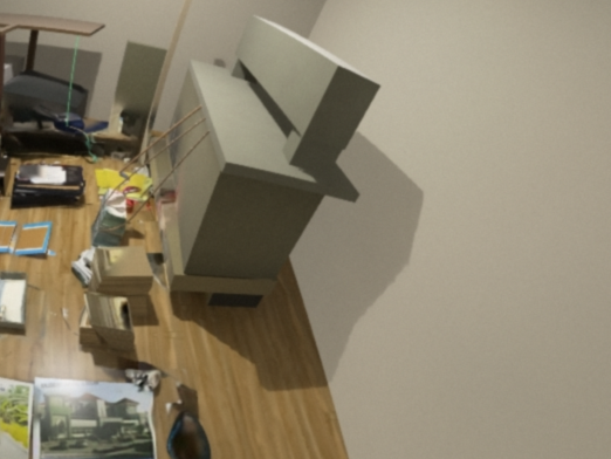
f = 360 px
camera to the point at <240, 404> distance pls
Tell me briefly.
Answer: Depth: 1.42 m.
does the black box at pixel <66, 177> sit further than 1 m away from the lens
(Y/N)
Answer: Y
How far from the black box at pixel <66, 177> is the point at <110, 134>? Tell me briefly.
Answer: Roughly 0.57 m.
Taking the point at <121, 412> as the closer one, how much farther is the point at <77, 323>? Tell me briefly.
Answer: Roughly 0.21 m.
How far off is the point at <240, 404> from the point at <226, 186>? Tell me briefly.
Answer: Roughly 0.93 m in a straight line.
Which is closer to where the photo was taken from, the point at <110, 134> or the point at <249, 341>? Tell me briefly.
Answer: The point at <249, 341> sits closer.
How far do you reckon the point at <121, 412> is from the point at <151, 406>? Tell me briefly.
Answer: Estimated: 0.13 m.
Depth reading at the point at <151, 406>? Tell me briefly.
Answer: Maybe 1.18 m.
